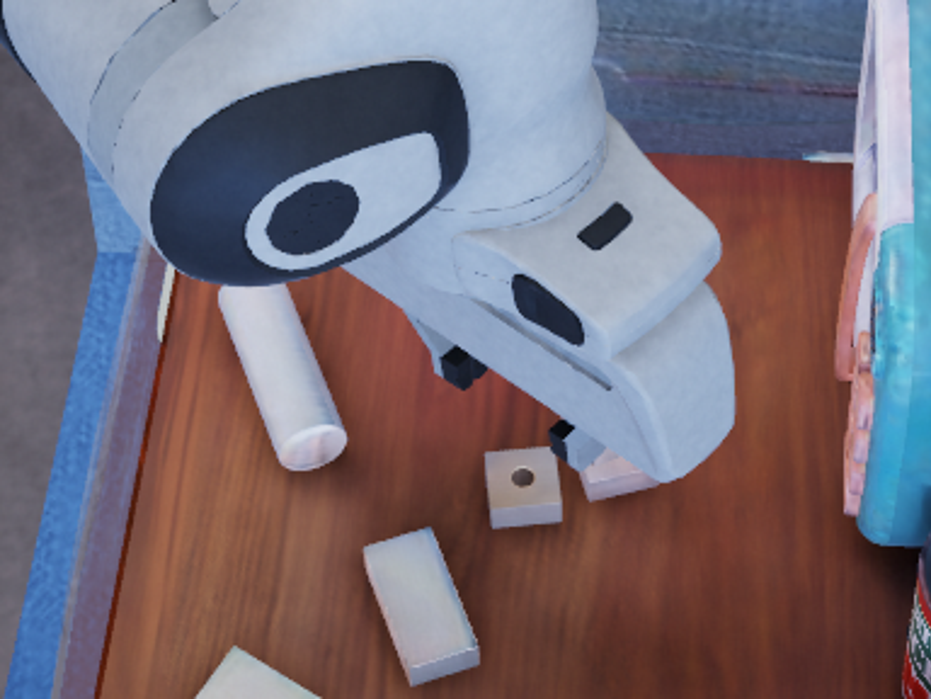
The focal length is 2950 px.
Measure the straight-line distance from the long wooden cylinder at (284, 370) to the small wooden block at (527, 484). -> Approximately 0.1 m
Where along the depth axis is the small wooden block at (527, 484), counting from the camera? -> Approximately 1.2 m
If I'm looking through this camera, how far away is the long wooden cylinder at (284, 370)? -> Approximately 1.2 m
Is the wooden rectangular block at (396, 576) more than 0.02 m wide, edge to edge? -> Yes
